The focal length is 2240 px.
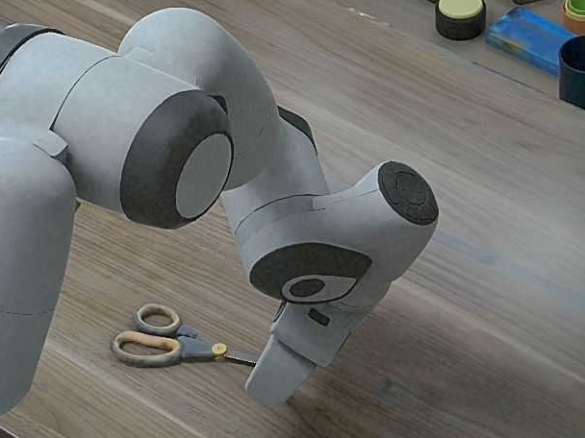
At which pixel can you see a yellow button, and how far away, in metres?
(452, 13), 2.849 metres

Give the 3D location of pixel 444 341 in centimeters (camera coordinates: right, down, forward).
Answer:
(15.2, 12.3, 225.1)

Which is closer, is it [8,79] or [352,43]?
[8,79]

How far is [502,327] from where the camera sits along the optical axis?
89.05 inches

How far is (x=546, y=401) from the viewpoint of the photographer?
2.183 metres

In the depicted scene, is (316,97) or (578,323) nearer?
(578,323)

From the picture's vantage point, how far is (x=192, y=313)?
2.300 metres

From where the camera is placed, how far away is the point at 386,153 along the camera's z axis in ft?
8.104

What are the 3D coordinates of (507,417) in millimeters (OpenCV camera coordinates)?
(208, 192, 2171)

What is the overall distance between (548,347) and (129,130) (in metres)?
0.763

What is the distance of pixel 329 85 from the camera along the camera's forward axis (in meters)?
2.564

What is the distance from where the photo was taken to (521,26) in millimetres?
2855

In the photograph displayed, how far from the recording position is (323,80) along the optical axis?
2571 millimetres

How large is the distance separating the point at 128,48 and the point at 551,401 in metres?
0.677

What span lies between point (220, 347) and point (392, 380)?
0.578ft

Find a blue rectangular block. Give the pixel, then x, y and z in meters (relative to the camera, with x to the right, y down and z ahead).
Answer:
(538, 47), at (0.309, -0.216, 2.821)

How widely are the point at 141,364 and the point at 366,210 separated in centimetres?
36.7

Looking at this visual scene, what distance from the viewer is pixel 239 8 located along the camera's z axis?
268.1 centimetres

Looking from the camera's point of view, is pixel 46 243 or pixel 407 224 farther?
pixel 407 224
